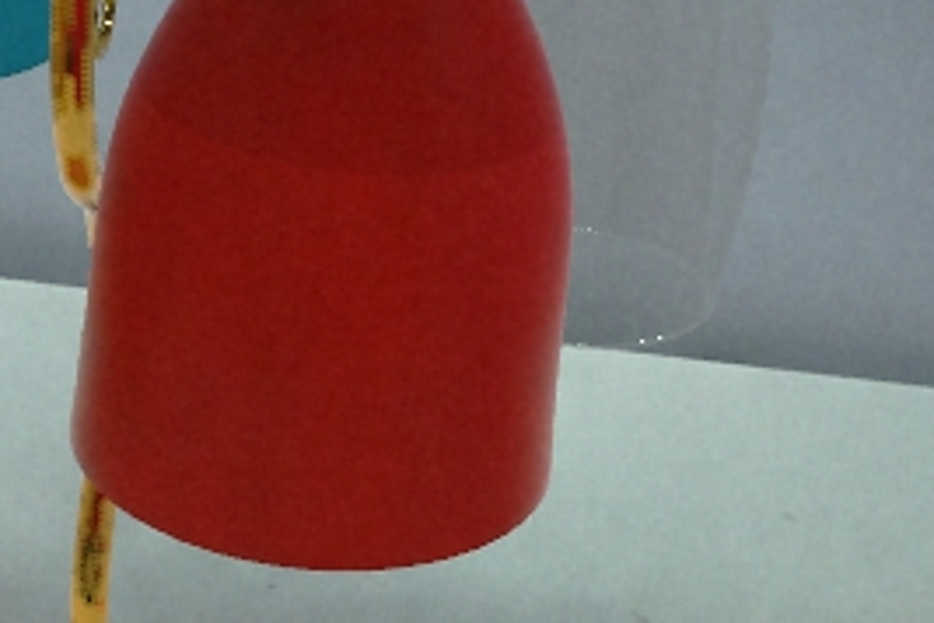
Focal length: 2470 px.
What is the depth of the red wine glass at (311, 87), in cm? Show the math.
Actual size: about 6.9 cm
Endpoints: (133, 71), (563, 111)
Size in the image = sqrt((563 - 133)^2 + (111 - 71)^2) = 432 px
Distance = focal length * actual size / size in the image = 2470 * 6.9 / 432 = 39.5 cm
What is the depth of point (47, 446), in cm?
75.7
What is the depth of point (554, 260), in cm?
39.7
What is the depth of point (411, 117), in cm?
37.3
